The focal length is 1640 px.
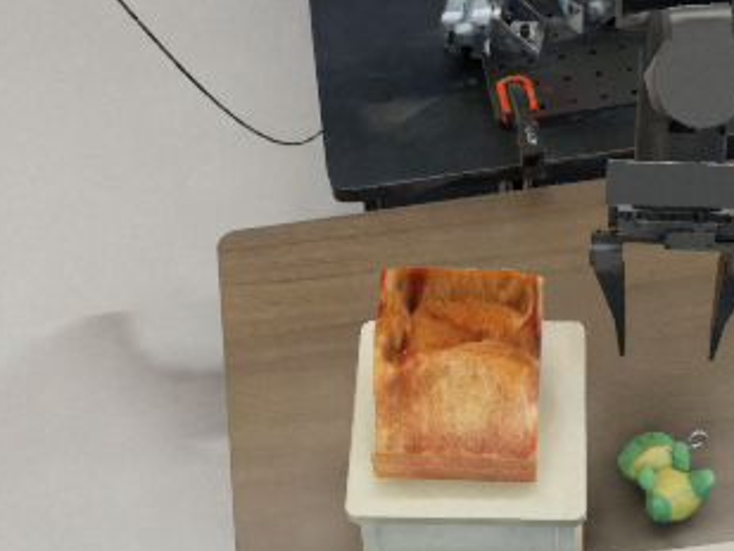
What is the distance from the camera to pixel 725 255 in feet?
3.455

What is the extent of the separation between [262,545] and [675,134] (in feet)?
1.287

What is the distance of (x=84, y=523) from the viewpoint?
1.978 m

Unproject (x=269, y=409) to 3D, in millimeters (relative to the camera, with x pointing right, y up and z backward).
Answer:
(-71, -98, -1190)

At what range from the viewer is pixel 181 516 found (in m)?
1.970

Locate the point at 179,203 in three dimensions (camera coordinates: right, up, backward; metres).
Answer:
(-0.260, 0.100, -2.284)

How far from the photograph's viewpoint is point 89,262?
2.234 meters

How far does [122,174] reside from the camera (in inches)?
91.65

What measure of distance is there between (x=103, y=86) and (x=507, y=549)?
1547 millimetres

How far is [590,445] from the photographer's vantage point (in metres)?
1.147

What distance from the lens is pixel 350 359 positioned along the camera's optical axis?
3.973 ft

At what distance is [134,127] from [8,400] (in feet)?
1.585

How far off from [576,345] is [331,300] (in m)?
0.245

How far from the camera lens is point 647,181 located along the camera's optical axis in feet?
3.143
